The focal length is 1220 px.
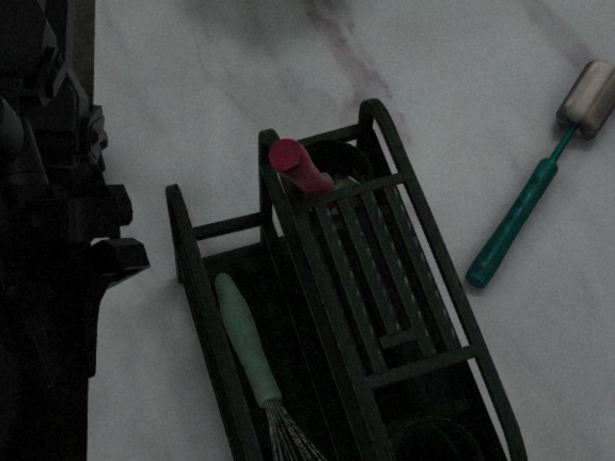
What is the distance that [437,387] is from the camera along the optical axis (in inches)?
38.74

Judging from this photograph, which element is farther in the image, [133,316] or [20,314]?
[133,316]

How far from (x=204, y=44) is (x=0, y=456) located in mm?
638

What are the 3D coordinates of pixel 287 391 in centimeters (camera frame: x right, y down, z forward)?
(-1.8, 14.4, 109.3)

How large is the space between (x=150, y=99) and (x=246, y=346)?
0.349m

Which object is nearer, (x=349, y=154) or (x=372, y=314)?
(x=349, y=154)

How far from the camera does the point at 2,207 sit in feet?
2.951

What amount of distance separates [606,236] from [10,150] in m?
0.595

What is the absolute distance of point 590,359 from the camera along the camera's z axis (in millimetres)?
1124

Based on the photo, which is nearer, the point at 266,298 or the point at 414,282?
the point at 414,282

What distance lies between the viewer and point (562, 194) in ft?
3.952

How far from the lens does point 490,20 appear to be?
51.28 inches

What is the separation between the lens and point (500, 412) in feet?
2.695

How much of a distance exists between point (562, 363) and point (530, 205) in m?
0.157

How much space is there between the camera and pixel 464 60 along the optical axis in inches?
50.31

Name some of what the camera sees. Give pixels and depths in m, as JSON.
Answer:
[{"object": "teal handled utensil", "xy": [600, 93], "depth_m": 1.207}, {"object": "green handled whisk", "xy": [271, 395], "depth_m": 0.985}, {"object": "pink handled utensil", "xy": [309, 181], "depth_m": 0.857}]

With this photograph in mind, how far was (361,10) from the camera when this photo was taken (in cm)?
130.6

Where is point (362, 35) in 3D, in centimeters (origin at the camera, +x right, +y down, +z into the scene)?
(5.8, -20.6, 129.0)
